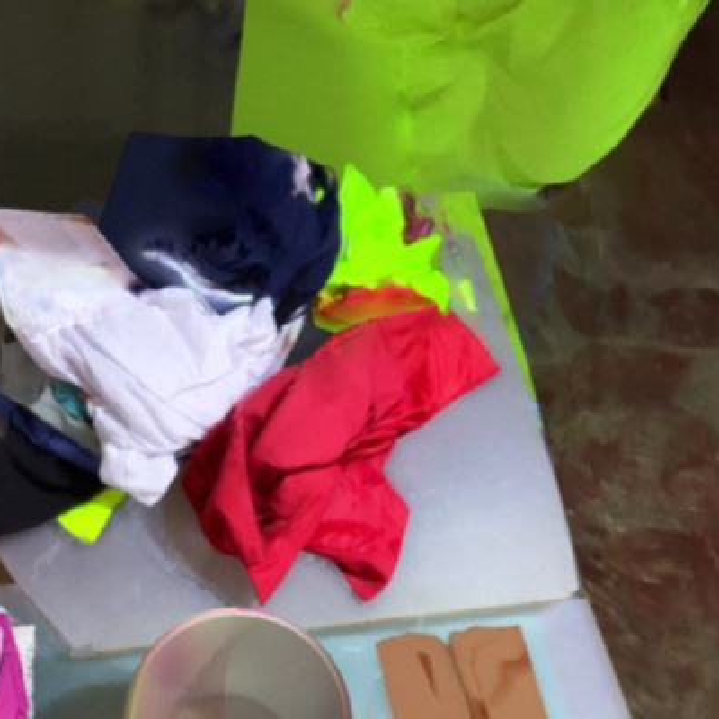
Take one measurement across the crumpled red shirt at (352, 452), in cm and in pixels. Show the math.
Actual size ≈ 32.6 cm
Edge pixels: (283, 368), (407, 518)
Size in the image = √((407 − 283)² + (518 − 368)²) = 195 px
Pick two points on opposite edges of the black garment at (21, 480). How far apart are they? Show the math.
Actual size ≈ 16.4 cm
Edge pixels: (0, 435), (43, 524)
Size in the image = √((43 − 0)² + (524 − 435)²) = 99 px
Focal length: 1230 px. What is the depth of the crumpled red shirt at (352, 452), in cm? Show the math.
Depth = focal length × actual size / size in the image = 1230 × 32.6 / 195 = 205.6 cm
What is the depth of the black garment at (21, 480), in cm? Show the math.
Depth = focal length × actual size / size in the image = 1230 × 16.4 / 99 = 203.8 cm
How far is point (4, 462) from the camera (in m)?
1.999
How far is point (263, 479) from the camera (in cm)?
190.2
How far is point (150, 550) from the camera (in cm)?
200.4
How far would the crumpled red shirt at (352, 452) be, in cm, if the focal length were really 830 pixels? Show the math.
Depth = focal length × actual size / size in the image = 830 × 32.6 / 195 = 138.8 cm
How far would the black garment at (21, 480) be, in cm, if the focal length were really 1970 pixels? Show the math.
Depth = focal length × actual size / size in the image = 1970 × 16.4 / 99 = 326.3 cm
